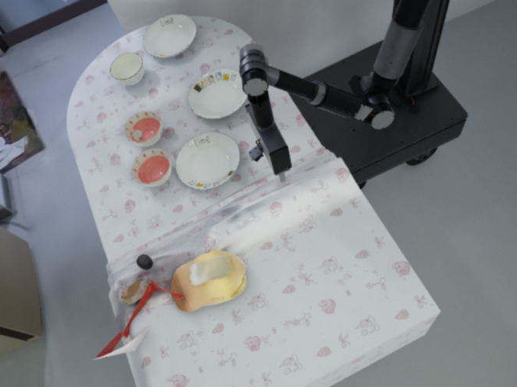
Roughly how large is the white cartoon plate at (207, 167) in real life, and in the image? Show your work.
Physical span ≈ 20.3 cm
Edges: (180, 179), (235, 142)
Span in the image = √((235 - 180)² + (179 - 142)²) = 66 px
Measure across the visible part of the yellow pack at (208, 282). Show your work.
Physical span ≈ 12.8 cm
Edges: (200, 255), (216, 304)
Span in the image = √((216 - 200)² + (304 - 255)²) = 52 px
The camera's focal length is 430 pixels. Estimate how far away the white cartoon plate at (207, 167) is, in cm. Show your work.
Distance from the camera = focal length · physical span / span in the image = 430 · 20.3 / 66 = 132.3 cm
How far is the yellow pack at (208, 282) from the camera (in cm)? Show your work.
Distance from the camera = focal length · physical span / span in the image = 430 · 12.8 / 52 = 105.8 cm
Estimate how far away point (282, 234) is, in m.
1.123
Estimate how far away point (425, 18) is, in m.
1.373
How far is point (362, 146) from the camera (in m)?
1.669
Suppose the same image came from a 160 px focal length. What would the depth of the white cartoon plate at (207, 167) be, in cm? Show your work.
Distance from the camera = focal length · physical span / span in the image = 160 · 20.3 / 66 = 49.2 cm
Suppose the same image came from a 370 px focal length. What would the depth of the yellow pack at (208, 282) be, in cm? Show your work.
Distance from the camera = focal length · physical span / span in the image = 370 · 12.8 / 52 = 91.1 cm
